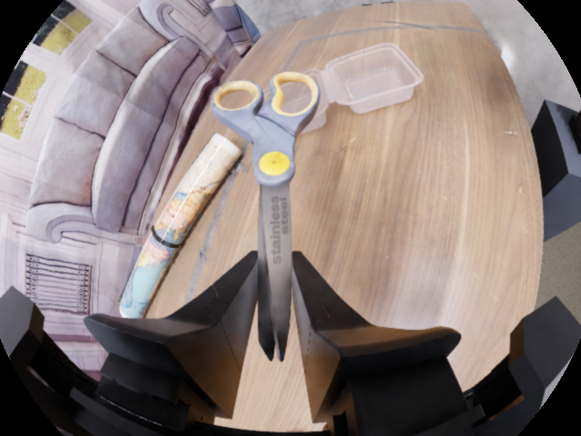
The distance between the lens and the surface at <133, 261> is 19 inches.
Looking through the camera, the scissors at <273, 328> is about 3 inches away.
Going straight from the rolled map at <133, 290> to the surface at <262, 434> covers 18 inches.
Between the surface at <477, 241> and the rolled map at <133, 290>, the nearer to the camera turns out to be the surface at <477, 241>.
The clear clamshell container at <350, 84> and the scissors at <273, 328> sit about 15 inches from each other.
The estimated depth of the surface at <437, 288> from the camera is 7 inches.
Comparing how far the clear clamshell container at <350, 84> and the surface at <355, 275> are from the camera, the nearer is the surface at <355, 275>.
